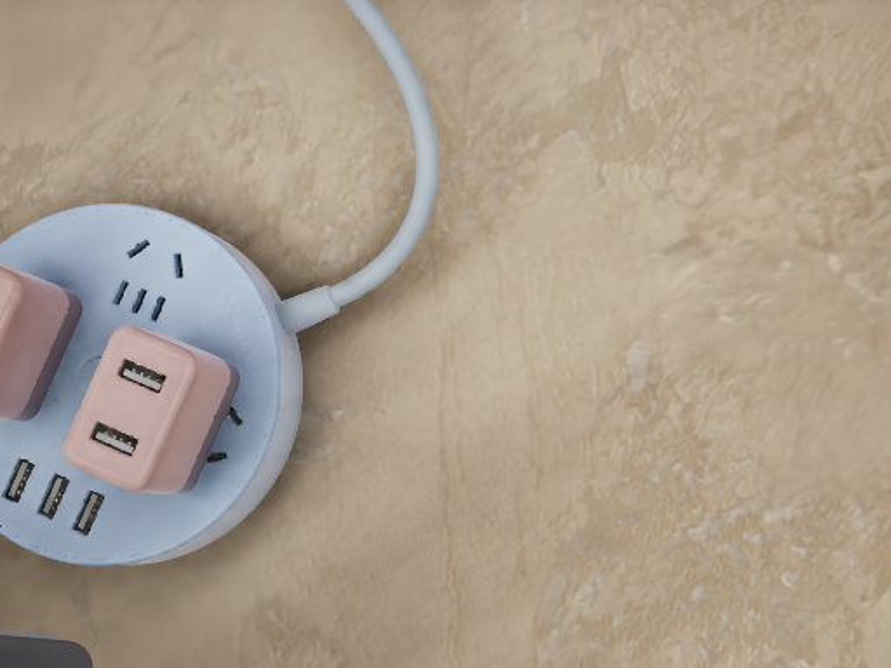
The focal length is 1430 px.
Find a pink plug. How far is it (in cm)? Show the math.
Position in the image: (162, 434)
Edge pixels: (120, 486), (183, 341)
Size in the image = √((183 - 120)² + (486 - 341)²) = 158 px
Physical size ≈ 4.3 cm
Distance from the camera = focal length · physical size / size in the image = 1430 · 4.3 / 158 = 38.9 cm
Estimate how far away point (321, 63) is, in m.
0.460
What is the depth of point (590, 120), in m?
0.447
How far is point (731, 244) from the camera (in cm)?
43.8
